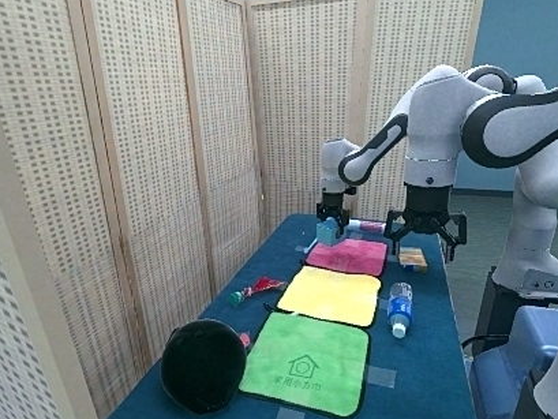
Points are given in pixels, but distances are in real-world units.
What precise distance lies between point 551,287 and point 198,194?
125.5 centimetres

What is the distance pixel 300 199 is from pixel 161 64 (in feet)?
3.176

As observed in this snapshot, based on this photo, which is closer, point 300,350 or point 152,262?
point 300,350

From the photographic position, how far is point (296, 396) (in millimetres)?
729

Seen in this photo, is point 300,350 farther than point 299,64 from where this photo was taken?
No

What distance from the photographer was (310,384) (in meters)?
0.759

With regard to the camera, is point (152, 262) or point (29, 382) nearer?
point (29, 382)

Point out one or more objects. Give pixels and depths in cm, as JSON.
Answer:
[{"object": "clear plastic bottle", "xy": [399, 296], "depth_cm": 97.4}, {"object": "green towel", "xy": [328, 381], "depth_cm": 76.5}, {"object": "yellow towel", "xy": [358, 309], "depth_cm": 101.5}, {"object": "pink towel", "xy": [340, 258], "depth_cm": 131.8}]

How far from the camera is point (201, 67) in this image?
138.5 cm

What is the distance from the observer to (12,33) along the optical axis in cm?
73.5

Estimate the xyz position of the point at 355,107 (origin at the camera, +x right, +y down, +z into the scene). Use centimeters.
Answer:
(34.8, -46.4, 161.2)

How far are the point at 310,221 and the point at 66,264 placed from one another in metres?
1.081

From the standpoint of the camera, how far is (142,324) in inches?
45.55

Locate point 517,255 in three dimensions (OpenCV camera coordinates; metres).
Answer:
(0.720, 0.142, 1.053)

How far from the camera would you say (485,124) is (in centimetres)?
48.2

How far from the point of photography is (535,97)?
1.524 feet

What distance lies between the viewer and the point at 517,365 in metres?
0.931

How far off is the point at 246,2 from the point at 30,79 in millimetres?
1127
